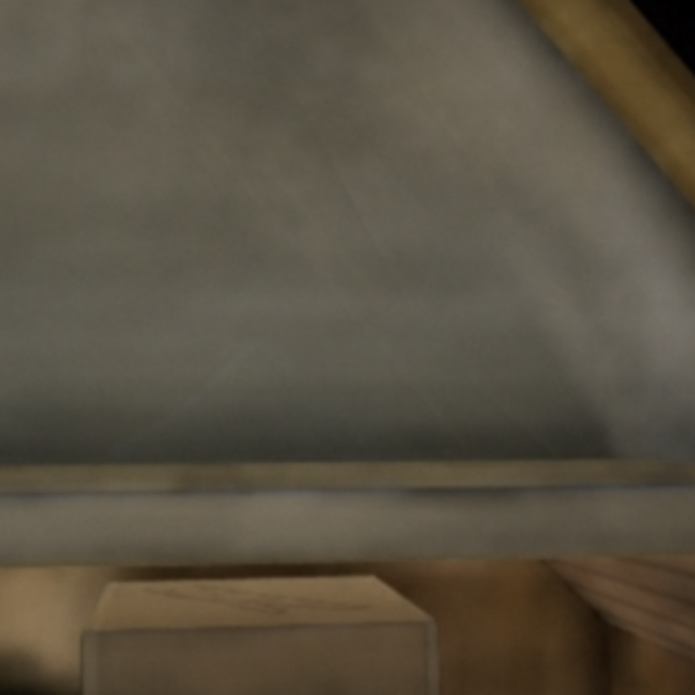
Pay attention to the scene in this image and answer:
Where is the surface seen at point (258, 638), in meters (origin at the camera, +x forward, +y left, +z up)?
(0.083, 0.007, -0.024)

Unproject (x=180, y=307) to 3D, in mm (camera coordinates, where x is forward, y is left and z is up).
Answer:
(118, 20, 5)

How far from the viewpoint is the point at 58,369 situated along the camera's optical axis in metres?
0.115

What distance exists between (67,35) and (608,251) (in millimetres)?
71

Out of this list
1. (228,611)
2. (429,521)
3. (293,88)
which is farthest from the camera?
(293,88)

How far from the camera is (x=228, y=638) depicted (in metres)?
0.082

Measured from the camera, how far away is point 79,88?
118mm

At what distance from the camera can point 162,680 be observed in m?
0.081

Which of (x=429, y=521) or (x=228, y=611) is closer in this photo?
(x=429, y=521)

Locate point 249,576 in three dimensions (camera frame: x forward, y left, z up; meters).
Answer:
(0.112, 0.011, -0.026)

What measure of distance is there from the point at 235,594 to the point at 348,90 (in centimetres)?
6.2

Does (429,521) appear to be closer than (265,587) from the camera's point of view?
Yes

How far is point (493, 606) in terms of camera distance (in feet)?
0.382

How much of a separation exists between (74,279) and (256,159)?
26mm

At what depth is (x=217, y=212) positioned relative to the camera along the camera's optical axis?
0.120 meters

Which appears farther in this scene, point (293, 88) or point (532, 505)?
point (293, 88)

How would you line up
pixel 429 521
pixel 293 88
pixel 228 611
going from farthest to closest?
pixel 293 88
pixel 228 611
pixel 429 521

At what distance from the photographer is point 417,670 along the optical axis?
8.5 cm

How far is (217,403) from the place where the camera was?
11.8cm

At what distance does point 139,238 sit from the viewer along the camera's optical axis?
4.64 inches

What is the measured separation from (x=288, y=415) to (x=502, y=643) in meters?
0.036
